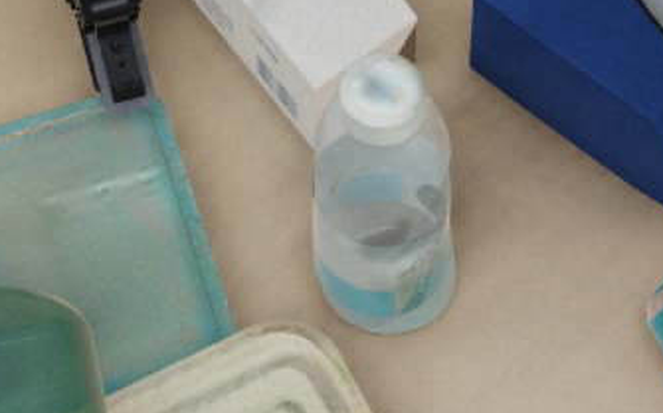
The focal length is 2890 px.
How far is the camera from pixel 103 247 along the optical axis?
1.21m

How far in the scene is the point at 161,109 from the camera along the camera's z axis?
4.060 ft

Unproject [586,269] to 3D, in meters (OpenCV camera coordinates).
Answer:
(0.109, 0.027, 1.238)

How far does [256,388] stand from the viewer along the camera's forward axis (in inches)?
45.49

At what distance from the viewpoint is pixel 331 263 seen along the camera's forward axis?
117.9cm

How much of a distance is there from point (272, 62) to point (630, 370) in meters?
0.20

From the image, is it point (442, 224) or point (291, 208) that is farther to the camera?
point (291, 208)

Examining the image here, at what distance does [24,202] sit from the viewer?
4.002ft

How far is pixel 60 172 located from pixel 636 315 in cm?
25.2

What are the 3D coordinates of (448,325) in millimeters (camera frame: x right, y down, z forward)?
(50, 50, 1226)

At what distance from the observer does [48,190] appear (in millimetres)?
1223

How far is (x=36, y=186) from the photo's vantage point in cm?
122.4

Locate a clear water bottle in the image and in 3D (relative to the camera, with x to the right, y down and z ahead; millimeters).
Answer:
[373, 253], at (17, 19, 1152)

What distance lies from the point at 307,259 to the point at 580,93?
0.449 ft

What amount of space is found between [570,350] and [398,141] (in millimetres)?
163

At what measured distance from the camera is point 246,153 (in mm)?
1268

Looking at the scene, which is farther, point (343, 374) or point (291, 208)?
point (291, 208)

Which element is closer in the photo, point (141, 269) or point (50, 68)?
point (141, 269)
